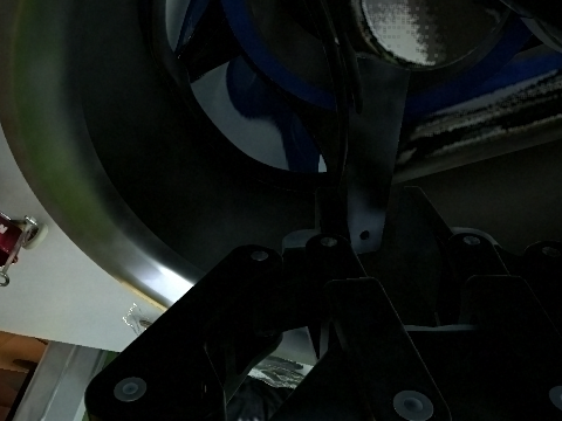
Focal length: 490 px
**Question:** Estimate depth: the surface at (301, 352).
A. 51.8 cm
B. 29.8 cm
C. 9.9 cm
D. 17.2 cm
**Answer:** D.

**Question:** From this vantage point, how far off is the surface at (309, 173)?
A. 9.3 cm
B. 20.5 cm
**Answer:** B.

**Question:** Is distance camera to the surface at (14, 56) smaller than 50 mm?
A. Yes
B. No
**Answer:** B.

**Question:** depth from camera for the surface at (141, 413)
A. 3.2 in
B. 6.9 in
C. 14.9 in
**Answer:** A.

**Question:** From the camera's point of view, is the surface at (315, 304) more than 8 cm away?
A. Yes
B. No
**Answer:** A.

